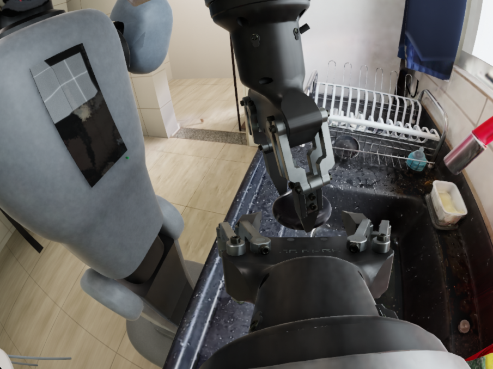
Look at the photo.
how much further forward from the jaw tips to the surface at (140, 37)
=> 0.070 m
how much to nudge the hand left or right for the surface at (140, 37)
=> 0.246 m left
Should you shift left or right to be lined up with the surface at (142, 67)?
=> Left
If I want the fingers aimed exactly at the surface at (327, 202), how do I shift them without going forward?
=> 0.028 m right / 0.008 m up
0.025 m forward along the gripper axis — would that still leave it short of the surface at (327, 202)?
=> Nope
gripper pushed 0.2 m where it points... still short of the surface at (142, 67)?
=> Nope
